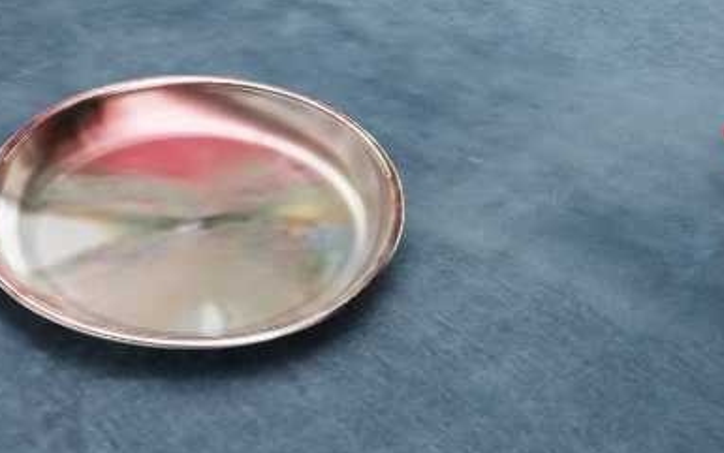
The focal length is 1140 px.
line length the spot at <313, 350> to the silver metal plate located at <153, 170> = 97 millimetres.
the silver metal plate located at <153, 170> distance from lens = 379 millimetres.
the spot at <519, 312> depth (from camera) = 339 millimetres.
